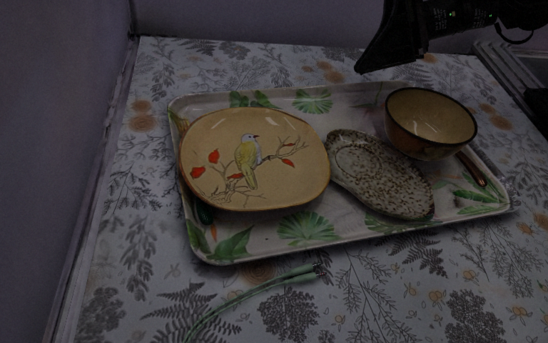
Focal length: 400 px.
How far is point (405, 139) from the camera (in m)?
0.552
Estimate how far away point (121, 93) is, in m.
0.681
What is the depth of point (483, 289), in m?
0.473
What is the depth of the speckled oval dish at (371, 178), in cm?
55.5
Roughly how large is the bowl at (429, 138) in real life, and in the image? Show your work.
True size ~ 13.1 cm
Edge pixels: (383, 123), (477, 123)
Size in pixels = 477 - 383 = 94 px
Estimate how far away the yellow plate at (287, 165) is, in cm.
53.0
